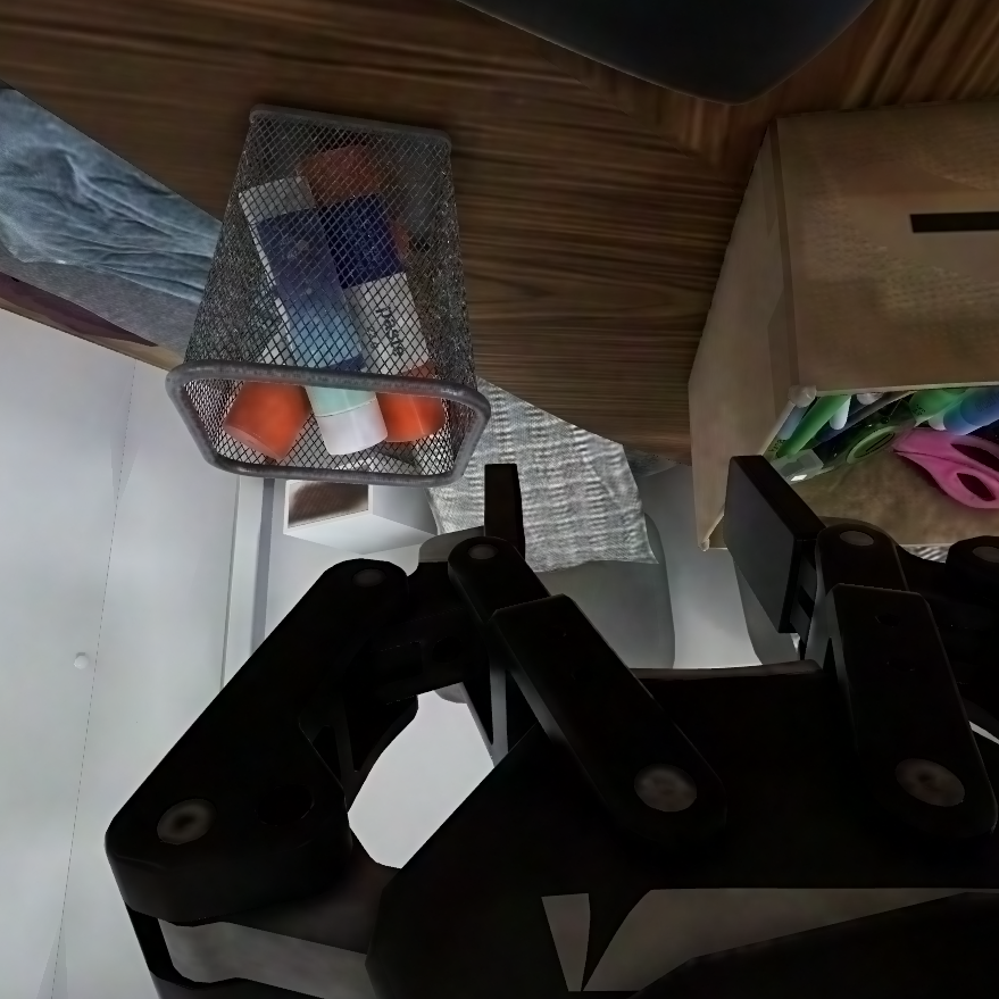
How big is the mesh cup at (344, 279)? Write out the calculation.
True size: about 13.4 cm
Edge pixels: (315, 480), (369, 119)
Size in the image = sqrt((369 - 315)^2 + (480 - 119)^2) = 365 px
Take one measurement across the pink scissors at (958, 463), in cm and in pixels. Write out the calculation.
True size: about 3.3 cm
Edge pixels: (942, 488), (977, 436)
Size in the image = sqrt((977 - 942)^2 + (488 - 436)^2) = 63 px
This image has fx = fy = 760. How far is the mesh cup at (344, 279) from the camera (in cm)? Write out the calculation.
Distance = focal length * true size / size in the image = 760 * 13.4 / 365 = 27.9 cm
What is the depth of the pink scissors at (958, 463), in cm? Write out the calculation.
Distance = focal length * true size / size in the image = 760 * 3.3 / 63 = 39.8 cm
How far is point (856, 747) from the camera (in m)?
0.080
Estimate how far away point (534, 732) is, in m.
0.091
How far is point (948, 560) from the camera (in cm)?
12.1
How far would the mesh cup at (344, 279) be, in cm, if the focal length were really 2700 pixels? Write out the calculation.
Distance = focal length * true size / size in the image = 2700 * 13.4 / 365 = 99.1 cm
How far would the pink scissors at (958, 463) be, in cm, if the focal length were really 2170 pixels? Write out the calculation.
Distance = focal length * true size / size in the image = 2170 * 3.3 / 63 = 113.7 cm
